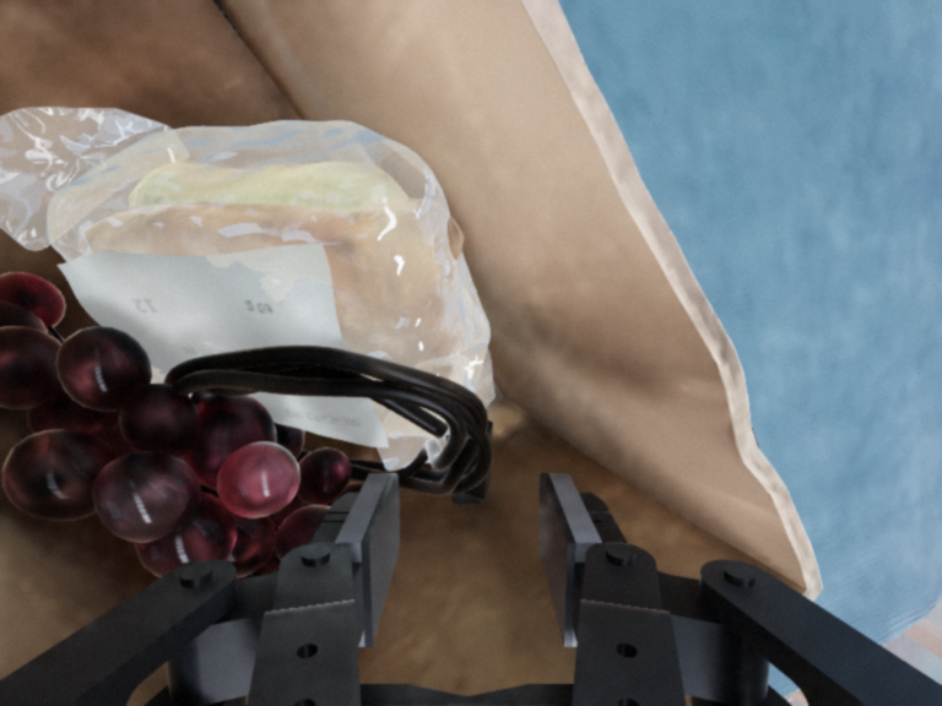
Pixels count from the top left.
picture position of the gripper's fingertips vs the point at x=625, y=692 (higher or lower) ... Higher.
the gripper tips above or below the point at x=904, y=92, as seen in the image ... Below.
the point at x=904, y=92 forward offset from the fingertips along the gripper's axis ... 21.7 cm.
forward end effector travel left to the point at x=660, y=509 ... 1.6 cm.
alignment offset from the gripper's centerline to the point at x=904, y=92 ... Right by 25.0 cm, up by 15.4 cm.
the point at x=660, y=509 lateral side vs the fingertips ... Right.
